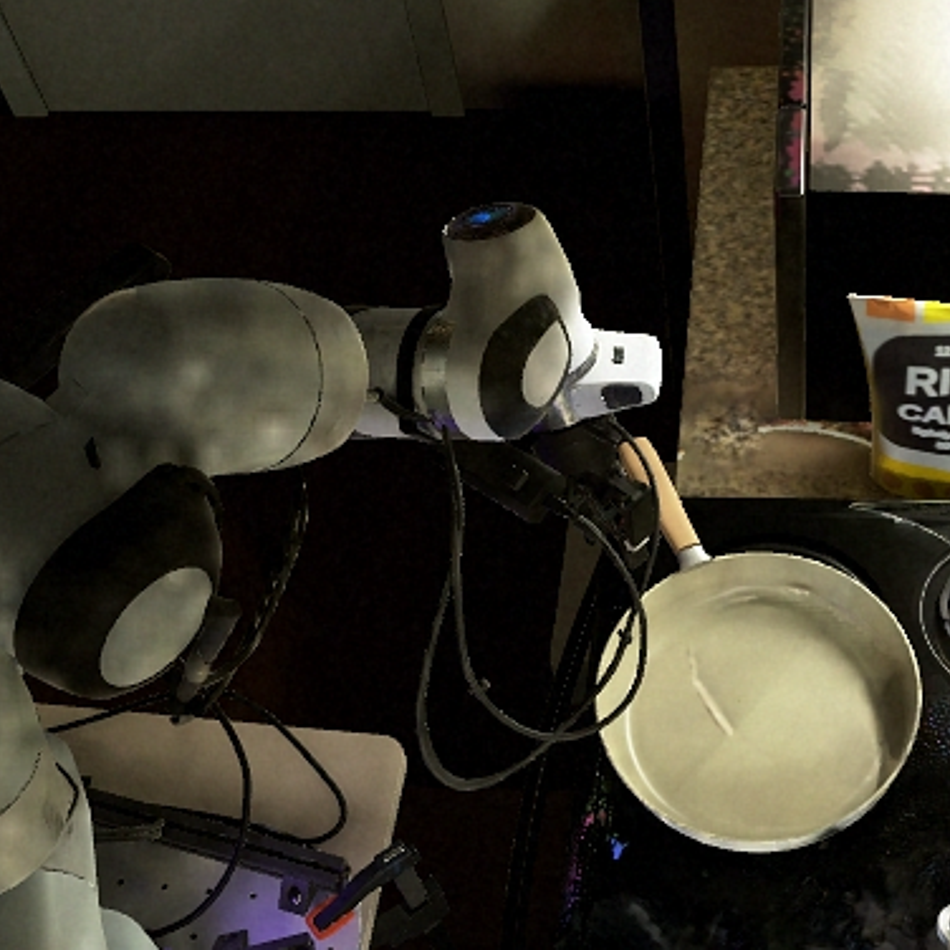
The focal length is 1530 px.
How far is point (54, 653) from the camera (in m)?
0.708
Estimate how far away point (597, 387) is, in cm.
118.2
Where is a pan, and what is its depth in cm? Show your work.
Position in the image: (787, 741)
Edges: (637, 798), (800, 556)
Size in the image = √((800 − 637)² + (798 − 556)²) = 292 px
Actual size ≈ 27.0 cm
Depth = focal length × actual size ÷ size in the image = 1530 × 27.0 ÷ 292 = 141.5 cm
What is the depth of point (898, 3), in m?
1.600
